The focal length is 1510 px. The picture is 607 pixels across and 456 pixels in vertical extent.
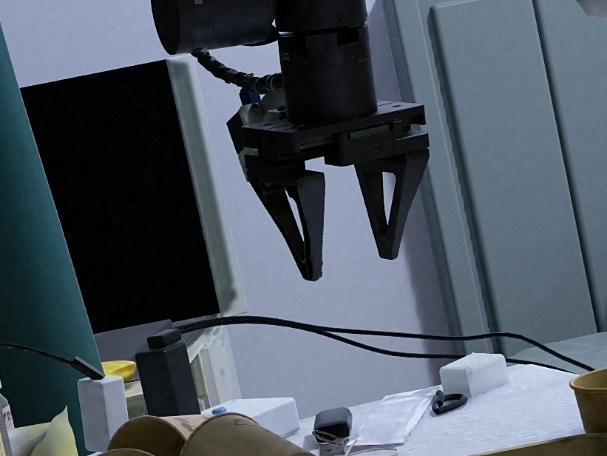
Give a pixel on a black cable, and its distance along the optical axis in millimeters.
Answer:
[228, 318], 1243 millimeters

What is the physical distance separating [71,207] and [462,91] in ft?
2.68

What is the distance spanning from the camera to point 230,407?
1.22 metres

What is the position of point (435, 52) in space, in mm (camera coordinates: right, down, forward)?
(254, -335, 2897)

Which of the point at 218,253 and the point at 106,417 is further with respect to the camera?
the point at 218,253

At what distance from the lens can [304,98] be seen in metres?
0.92

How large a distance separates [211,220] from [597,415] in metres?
1.79

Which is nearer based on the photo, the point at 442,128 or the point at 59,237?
the point at 59,237

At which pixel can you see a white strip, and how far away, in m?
[396, 428], 1.132 m

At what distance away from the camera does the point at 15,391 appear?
1.68 meters

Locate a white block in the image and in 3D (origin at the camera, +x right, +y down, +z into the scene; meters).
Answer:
[477, 366], at (0.140, 0.111, 1.208)

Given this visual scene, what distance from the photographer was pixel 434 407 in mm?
1168

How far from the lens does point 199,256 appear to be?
250.4cm

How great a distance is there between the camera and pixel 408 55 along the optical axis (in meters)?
2.84

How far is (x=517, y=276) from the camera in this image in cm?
291.8

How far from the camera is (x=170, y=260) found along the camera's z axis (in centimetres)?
250.7

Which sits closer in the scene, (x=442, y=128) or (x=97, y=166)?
(x=97, y=166)

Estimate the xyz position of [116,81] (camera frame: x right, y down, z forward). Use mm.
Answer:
(-306, -240, 2488)

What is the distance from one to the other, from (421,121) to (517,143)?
6.549ft

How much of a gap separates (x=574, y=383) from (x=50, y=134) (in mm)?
1835
